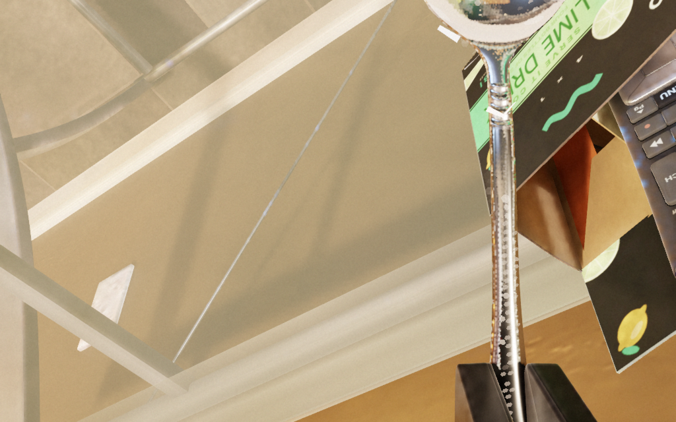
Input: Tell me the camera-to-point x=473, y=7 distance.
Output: about 18.7 centimetres
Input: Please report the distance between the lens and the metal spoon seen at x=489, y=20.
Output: about 18.5 centimetres
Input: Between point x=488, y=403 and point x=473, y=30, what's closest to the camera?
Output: point x=488, y=403
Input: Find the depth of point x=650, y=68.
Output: about 28.3 centimetres
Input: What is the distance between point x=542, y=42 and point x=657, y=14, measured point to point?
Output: about 6.7 centimetres
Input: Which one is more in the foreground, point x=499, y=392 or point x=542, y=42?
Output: point x=499, y=392
